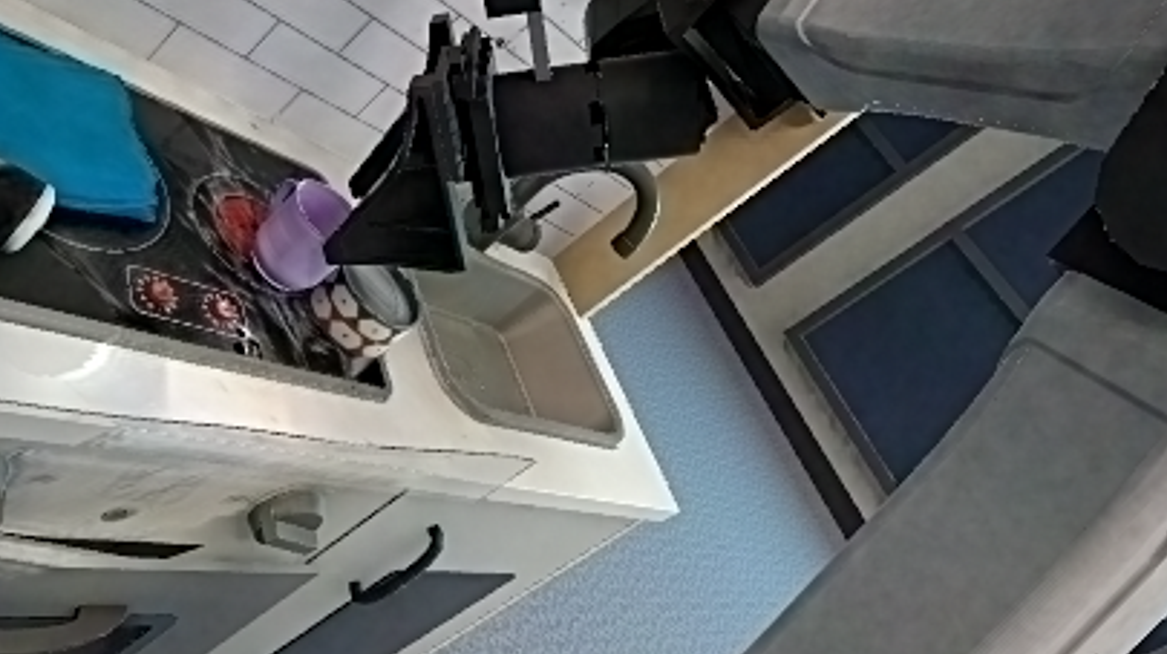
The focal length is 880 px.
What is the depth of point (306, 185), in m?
0.505
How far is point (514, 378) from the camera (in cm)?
81.1
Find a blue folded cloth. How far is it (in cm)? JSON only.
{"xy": [70, 151], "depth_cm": 43.1}
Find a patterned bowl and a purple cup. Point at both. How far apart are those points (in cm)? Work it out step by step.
Patterned bowl: pixel (344, 303), depth: about 50.8 cm
Purple cup: pixel (298, 257), depth: about 48.8 cm
Difference across the image: about 3.4 cm
Depth difference = 50.8 - 48.8 = 2.0 cm
Distance = sqrt(difference across the image^2 + depth difference^2) = sqrt(3.4^2 + 2.0^2) = 3.9 cm
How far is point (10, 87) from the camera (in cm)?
43.1
